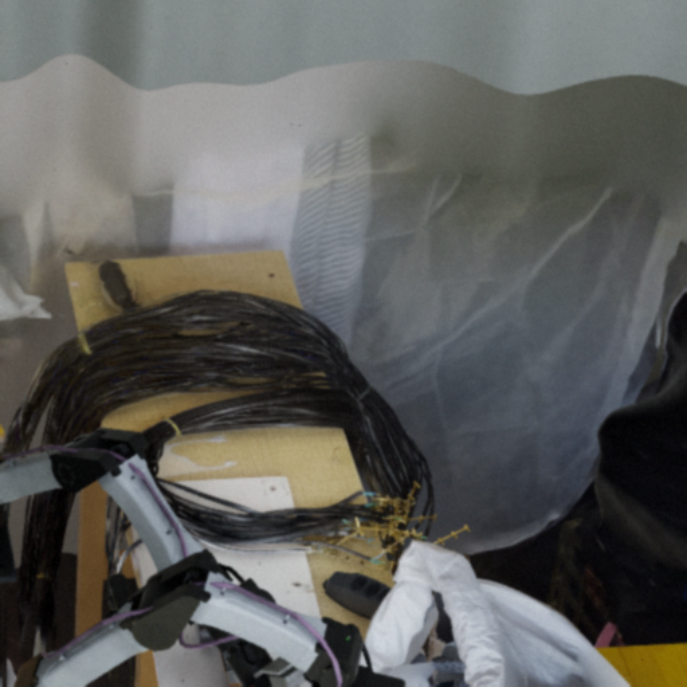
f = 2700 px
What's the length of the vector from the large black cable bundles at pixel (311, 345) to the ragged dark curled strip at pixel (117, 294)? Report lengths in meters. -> 0.37
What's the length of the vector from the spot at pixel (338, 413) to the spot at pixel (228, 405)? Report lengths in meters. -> 0.19
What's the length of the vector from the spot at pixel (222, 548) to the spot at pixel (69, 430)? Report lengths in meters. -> 0.45
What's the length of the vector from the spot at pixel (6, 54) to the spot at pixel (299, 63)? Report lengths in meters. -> 0.53
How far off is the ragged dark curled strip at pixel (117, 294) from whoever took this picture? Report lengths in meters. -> 4.77
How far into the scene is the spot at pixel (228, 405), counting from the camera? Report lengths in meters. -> 4.50
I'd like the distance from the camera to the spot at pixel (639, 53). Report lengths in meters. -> 4.93
